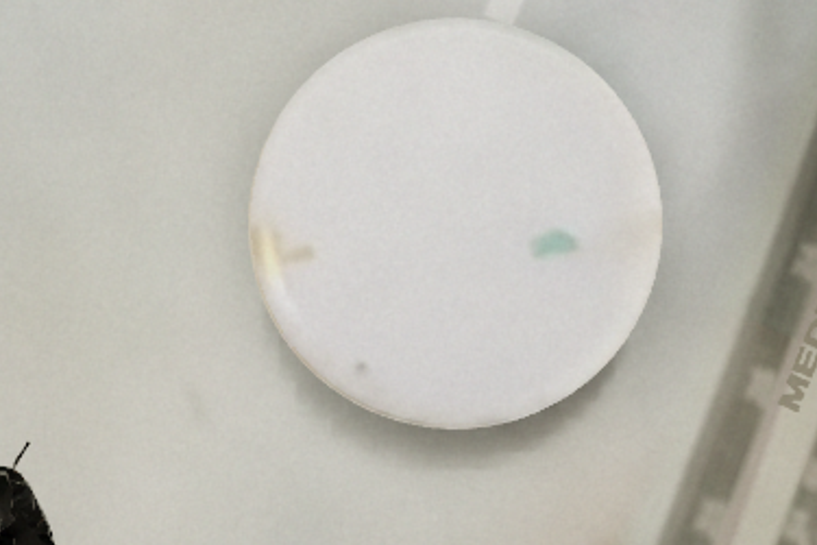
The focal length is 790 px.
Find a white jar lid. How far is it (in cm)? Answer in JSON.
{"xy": [445, 182], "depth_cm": 12.8}
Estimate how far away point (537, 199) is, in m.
0.128
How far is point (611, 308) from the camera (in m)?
0.127
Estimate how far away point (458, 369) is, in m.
0.126
